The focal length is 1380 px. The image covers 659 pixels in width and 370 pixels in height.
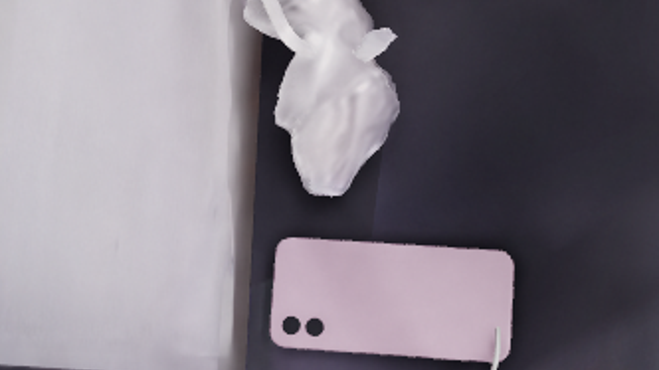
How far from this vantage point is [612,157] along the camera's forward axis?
0.879m

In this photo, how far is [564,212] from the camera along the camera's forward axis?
2.878ft

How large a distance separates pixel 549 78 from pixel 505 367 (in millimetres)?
187

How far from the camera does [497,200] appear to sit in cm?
88.3

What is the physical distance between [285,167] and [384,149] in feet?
0.216

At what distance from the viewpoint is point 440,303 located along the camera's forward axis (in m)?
0.869

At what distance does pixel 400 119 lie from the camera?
897 mm

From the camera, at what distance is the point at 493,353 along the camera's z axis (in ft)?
2.825

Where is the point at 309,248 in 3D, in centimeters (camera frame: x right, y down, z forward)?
(-1.3, 4.0, 88.3)

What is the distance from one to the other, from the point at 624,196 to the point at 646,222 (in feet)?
0.069

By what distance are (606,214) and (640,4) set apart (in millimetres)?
139

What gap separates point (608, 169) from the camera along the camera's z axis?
87.8cm

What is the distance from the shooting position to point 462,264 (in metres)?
0.871

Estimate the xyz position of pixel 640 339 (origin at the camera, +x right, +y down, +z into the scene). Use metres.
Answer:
(0.193, 0.096, 0.862)
